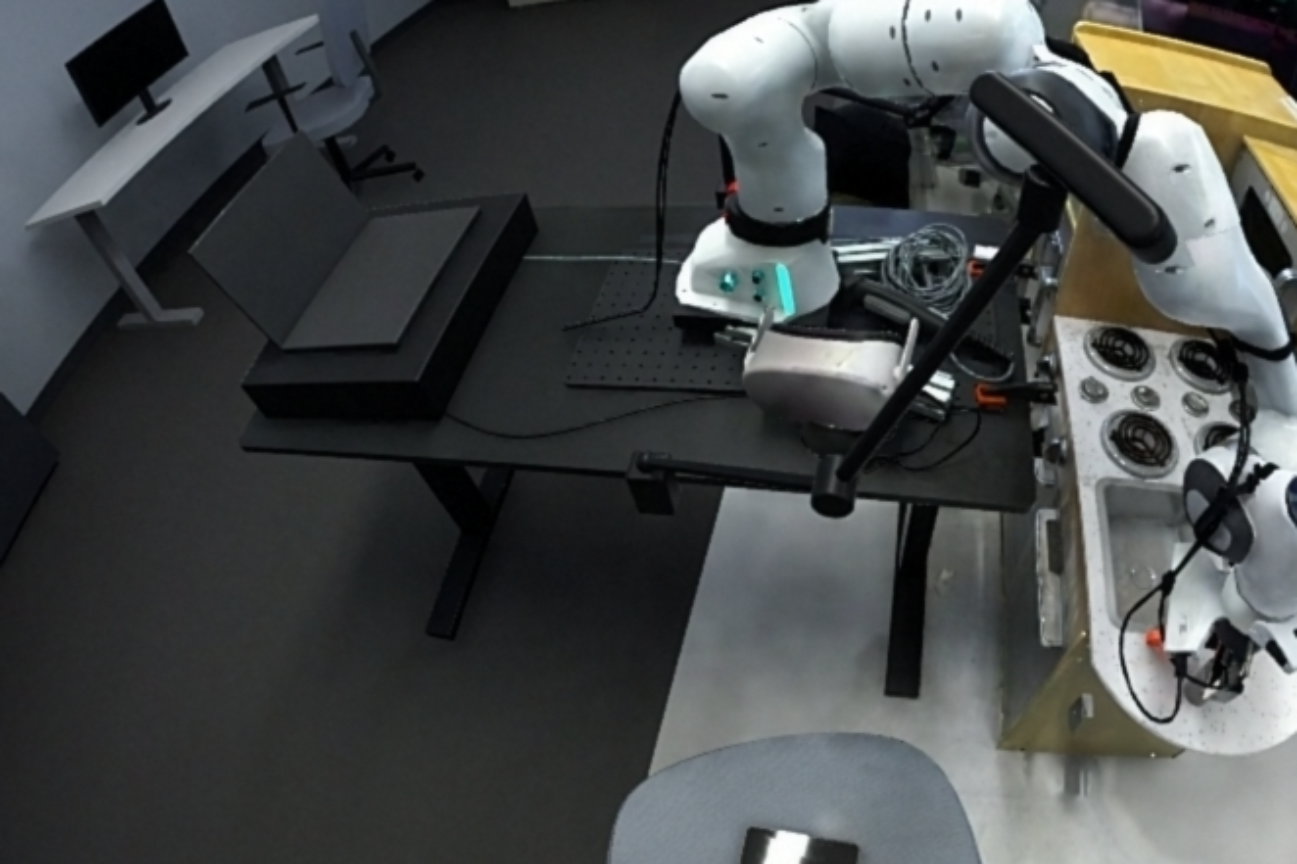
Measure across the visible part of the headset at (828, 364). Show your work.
Real size ≈ 10.9 cm
Edges: (823, 423), (832, 329)
Apparent size = √((832 - 823)² + (423 - 329)²) = 94 px
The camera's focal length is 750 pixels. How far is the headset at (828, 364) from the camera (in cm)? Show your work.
Distance = focal length · real size / apparent size = 750 · 10.9 / 94 = 87.0 cm
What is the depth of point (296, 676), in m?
1.554
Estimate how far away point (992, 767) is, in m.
1.359
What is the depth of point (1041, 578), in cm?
109.2
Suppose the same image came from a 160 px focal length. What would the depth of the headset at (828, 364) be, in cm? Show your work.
Distance = focal length · real size / apparent size = 160 · 10.9 / 94 = 18.6 cm
